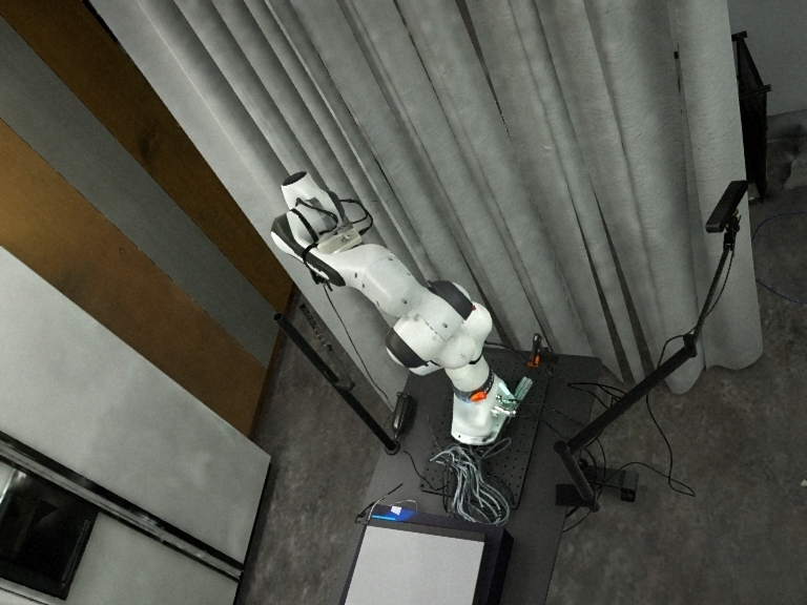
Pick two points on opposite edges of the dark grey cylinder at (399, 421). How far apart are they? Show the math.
Actual size ≈ 13.8 cm
Edge pixels: (397, 437), (405, 394)
Size in the image = √((405 - 397)² + (437 - 394)²) = 44 px
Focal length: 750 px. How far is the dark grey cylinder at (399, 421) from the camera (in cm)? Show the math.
Depth = focal length · actual size / size in the image = 750 · 13.8 / 44 = 235.2 cm
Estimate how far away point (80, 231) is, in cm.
264.9
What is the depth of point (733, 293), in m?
2.41
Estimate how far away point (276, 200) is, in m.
2.23
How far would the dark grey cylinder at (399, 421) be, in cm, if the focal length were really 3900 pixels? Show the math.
Depth = focal length · actual size / size in the image = 3900 · 13.8 / 44 = 1223.2 cm
